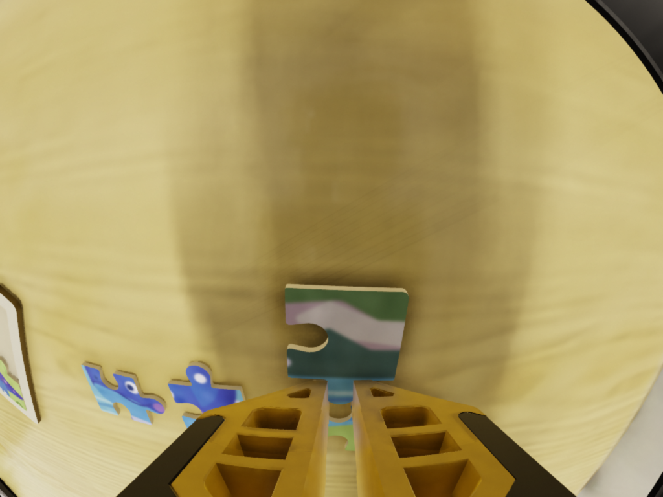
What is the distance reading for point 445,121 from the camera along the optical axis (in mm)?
76

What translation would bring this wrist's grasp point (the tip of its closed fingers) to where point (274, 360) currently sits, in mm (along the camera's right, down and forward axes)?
(-21, -7, 11)

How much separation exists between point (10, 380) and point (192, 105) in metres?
0.189

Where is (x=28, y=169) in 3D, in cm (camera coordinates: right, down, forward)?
(-11.0, -2.9, 8.0)

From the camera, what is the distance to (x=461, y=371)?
101mm

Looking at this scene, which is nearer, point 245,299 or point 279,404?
point 279,404

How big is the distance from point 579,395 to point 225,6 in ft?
0.644

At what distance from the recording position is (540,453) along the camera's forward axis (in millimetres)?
122

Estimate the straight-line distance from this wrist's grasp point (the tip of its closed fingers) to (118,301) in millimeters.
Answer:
80

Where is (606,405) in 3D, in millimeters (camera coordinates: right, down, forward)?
(141, 81, 112)

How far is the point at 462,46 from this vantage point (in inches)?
2.73

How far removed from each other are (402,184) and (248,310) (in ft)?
0.187

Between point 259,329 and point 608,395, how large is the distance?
16.7cm

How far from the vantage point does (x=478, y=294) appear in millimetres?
92

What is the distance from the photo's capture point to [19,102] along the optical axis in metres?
0.072

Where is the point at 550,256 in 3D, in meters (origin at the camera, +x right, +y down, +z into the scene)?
(0.069, 0.003, 0.087)

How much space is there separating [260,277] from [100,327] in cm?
7.1

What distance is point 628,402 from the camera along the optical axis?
11.4 centimetres

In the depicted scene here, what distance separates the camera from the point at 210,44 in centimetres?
7.0

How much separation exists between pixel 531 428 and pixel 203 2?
0.200m

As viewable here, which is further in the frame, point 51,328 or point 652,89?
point 51,328

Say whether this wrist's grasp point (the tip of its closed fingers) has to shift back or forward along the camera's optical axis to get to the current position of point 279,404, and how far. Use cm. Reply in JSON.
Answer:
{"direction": "back", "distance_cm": 2.1}

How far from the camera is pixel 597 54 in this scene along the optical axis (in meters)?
0.065

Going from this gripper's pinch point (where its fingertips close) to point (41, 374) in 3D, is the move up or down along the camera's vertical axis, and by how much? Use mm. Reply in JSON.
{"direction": "down", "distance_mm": 22}

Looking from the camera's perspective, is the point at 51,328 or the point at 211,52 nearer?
the point at 211,52
